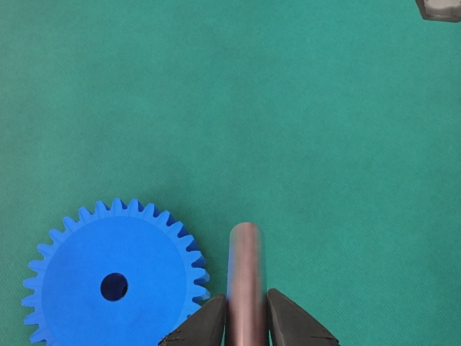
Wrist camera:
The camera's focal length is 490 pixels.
From the tips of the fingers, how far forward along the approach axis is the blue gear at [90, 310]? A rough figure will do. Answer: 0.09 meters.
For a straight-on approach to the blue gear, what lateral and vertical repositioning does the gripper need first? A rough figure will do. Answer: 0.08 meters to the left, 0.09 meters down.
